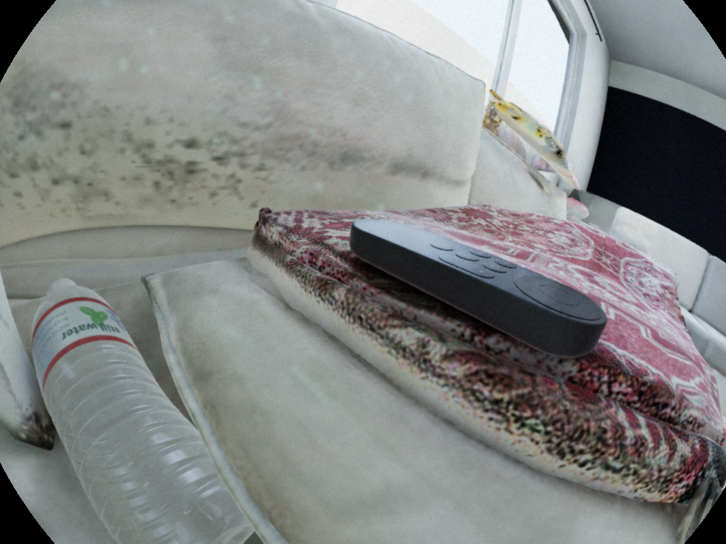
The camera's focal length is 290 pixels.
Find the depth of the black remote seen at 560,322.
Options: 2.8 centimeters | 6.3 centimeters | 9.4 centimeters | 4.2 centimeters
6.3 centimeters

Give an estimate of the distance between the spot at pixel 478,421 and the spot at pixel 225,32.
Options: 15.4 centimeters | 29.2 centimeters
29.2 centimeters

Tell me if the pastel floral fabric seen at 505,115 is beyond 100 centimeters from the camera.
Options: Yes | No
No

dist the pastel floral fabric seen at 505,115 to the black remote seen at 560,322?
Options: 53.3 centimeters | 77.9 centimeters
77.9 centimeters

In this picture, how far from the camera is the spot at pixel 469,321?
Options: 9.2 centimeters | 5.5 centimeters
9.2 centimeters

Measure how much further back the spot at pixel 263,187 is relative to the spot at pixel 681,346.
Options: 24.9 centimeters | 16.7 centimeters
24.9 centimeters

